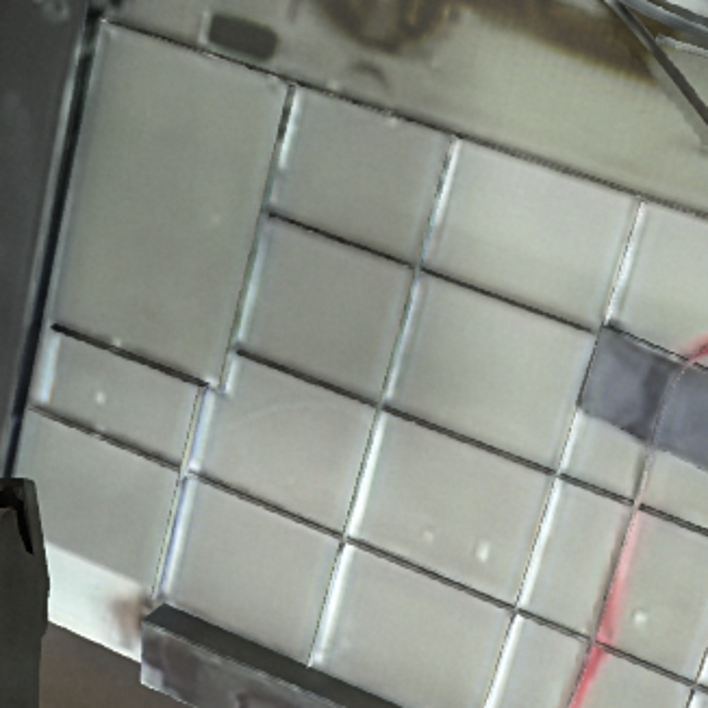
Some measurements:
How far are the surface at x=31, y=283 and the surface at x=591, y=454 from each other?
(A) 0.030 meters
(B) 0.083 meters
(C) 0.137 meters
(D) 0.050 meters
-> B
The surface at x=31, y=283 or the surface at x=40, y=544, which one's closer?
(A) the surface at x=31, y=283
(B) the surface at x=40, y=544
-> B
Distance from camera: which is greater, the surface at x=142, y=574 or the surface at x=617, y=609?
(A) the surface at x=617, y=609
(B) the surface at x=142, y=574
-> B
How far back from the lens is the surface at x=591, y=454?
(A) 0.392 meters
(B) 0.181 meters
-> B
What's the z-distance of the surface at x=224, y=96 from the camera?
(A) 0.190 meters
(B) 0.078 meters
(C) 0.296 meters
(D) 0.121 meters
-> A
Estimate the distance between the camera and the surface at x=259, y=107.
(A) 0.314 meters
(B) 0.188 meters
(C) 0.526 meters
(D) 0.879 meters
-> B
